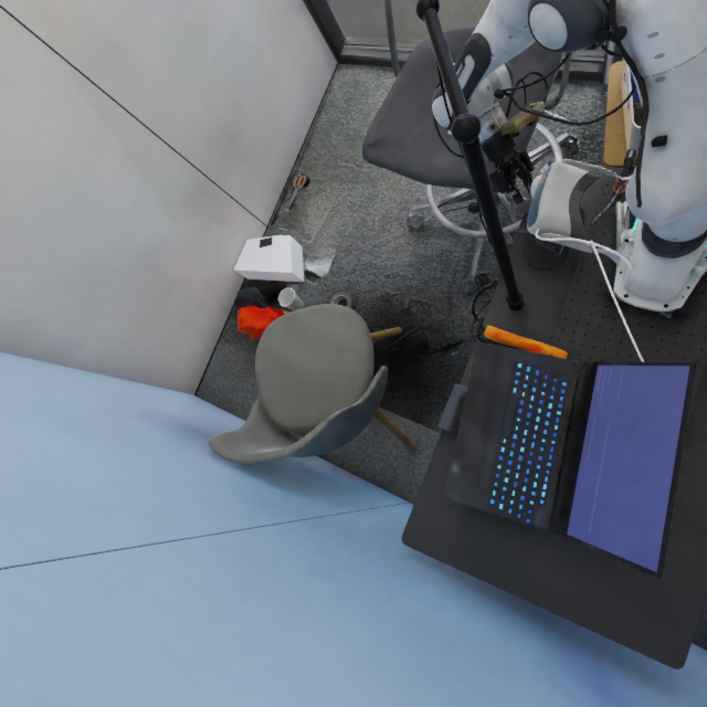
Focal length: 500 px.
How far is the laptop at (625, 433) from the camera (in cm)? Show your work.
Real size ≈ 35.6 cm
Edge pixels: (606, 555), (637, 361)
Size in the image = √((637 − 606)² + (555 − 361)²) = 196 px
Distance = focal length × real size / size in the image = 500 × 35.6 / 196 = 90.8 cm
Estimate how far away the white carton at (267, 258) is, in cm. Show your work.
Real size ≈ 31.9 cm
Edge pixels: (238, 258), (302, 258)
Size in the image = 302 − 238 = 64 px
Distance = focal length × real size / size in the image = 500 × 31.9 / 64 = 249.2 cm
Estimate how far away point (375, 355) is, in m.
2.19
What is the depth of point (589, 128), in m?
2.05
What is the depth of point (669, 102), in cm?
71.5
